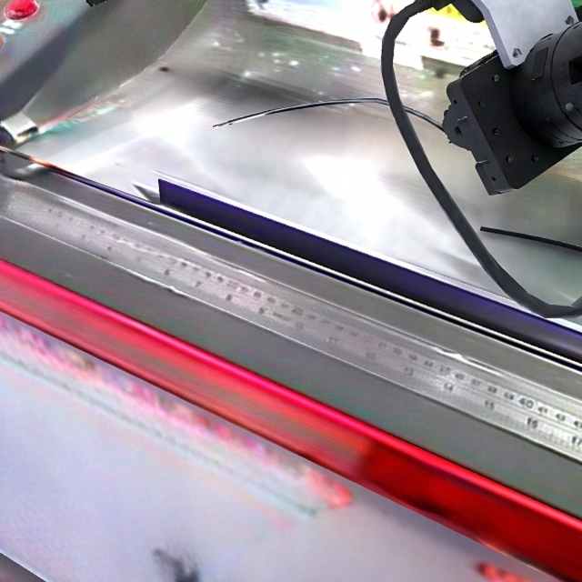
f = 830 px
<question>Check which of the spot at (496,166) and the cable at pixel (353,101) is farther from the camera.</question>
<answer>the cable at pixel (353,101)</answer>
<question>Depth check: is the spot at (96,311) in front of the spot at (557,373) from the camera's point of view? (Y/N)</question>
<answer>N</answer>
<question>Tell me the distance between the camera and the spot at (204,2).</question>
<answer>80.3 cm</answer>
<question>Kindly provide the distance between the spot at (204,2) and the cable at pixel (353,101).</question>
<answer>29.7 cm</answer>
<question>What's the camera's distance to the spot at (411,226)?</question>
<answer>58.1 cm</answer>
